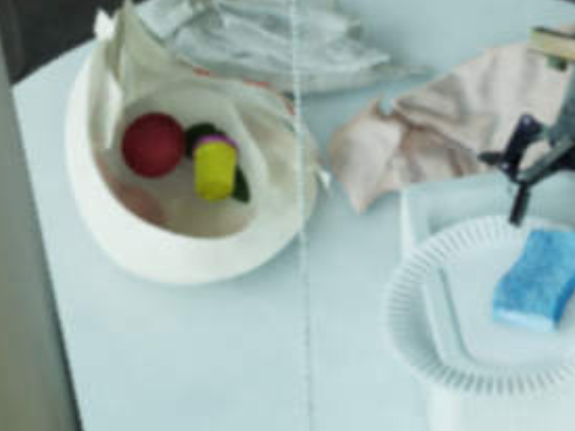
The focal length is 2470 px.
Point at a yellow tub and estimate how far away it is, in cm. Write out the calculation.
Position in the image: (210, 172)
Edge pixels: (216, 135), (216, 200)
Apparent size = 200 - 135 = 65 px
Actual size ≈ 6.8 cm
Distance = focal length * actual size / apparent size = 2470 * 6.8 / 65 = 258.4 cm
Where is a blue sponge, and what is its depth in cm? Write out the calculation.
Position in the image: (521, 291)
Edge pixels: (516, 263), (572, 293)
Apparent size = sqrt((572 - 516)^2 + (293 - 263)^2) = 64 px
Actual size ≈ 5.9 cm
Distance = focal length * actual size / apparent size = 2470 * 5.9 / 64 = 227.7 cm
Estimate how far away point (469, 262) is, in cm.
231.4
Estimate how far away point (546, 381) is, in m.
2.192
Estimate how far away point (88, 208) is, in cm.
248.9
